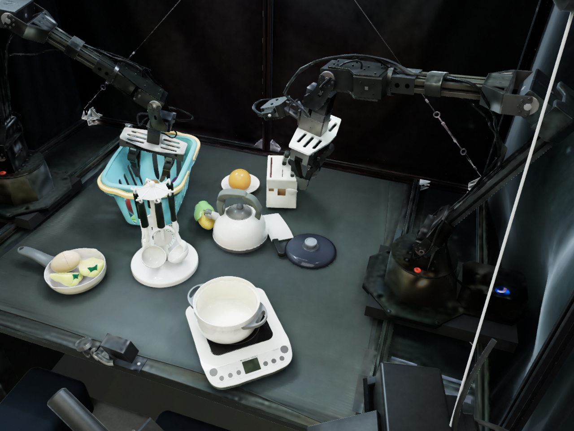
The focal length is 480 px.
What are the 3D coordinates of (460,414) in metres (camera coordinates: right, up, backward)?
(0.126, -0.144, -0.344)

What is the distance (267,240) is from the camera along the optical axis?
3.593 feet

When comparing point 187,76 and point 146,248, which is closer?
point 146,248

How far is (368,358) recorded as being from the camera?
85.1 centimetres

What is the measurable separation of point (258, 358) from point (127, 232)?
0.483 metres

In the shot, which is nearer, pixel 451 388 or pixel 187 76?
pixel 451 388

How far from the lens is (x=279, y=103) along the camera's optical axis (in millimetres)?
848

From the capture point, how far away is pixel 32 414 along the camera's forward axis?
34.83 inches

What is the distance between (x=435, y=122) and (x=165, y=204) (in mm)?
692

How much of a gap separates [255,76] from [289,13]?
0.626 ft

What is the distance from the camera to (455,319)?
0.873m

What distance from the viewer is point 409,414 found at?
340 mm

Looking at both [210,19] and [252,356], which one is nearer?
[252,356]

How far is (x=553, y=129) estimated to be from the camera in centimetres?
62.5

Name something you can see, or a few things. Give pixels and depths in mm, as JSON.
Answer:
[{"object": "orange fruit", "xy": [240, 178], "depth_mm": 1202}, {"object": "dark blue pot lid", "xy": [314, 254], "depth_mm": 1043}, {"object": "toy serving spoon", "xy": [183, 250], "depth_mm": 1007}, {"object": "white pot", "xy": [235, 303], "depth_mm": 892}, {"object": "toy ladle", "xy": [155, 260], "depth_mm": 980}, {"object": "white toy kettle", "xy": [250, 235], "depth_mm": 1042}]

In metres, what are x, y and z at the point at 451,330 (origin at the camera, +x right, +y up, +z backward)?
(0.298, -0.208, -0.864)

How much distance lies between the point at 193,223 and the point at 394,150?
1.864 feet

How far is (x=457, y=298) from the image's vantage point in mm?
901
